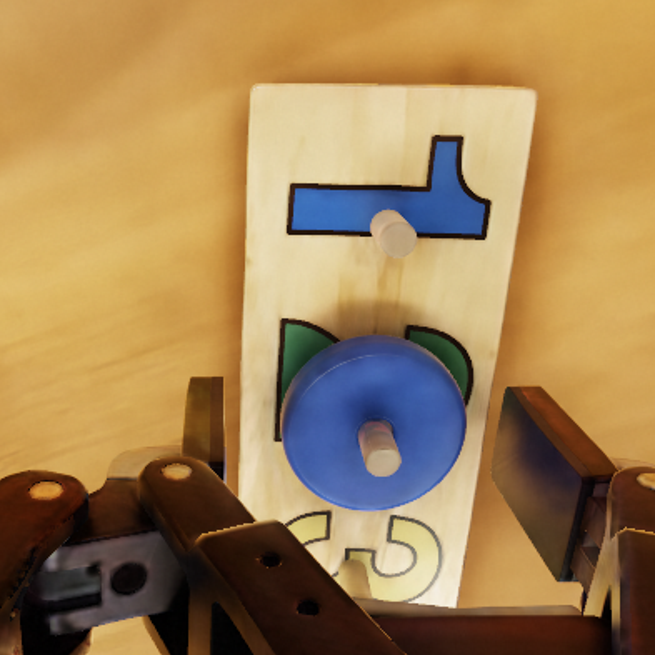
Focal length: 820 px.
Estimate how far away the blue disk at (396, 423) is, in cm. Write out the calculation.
Physical size ≈ 3.8 cm
Opposite edges: (280, 423), (466, 423)
Apparent size = 466 − 280 = 186 px
Distance from the camera = focal length × physical size ÷ apparent size = 820 × 3.8 ÷ 186 = 16.8 cm
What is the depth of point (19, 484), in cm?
11.6
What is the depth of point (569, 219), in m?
0.172
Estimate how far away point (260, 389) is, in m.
0.174
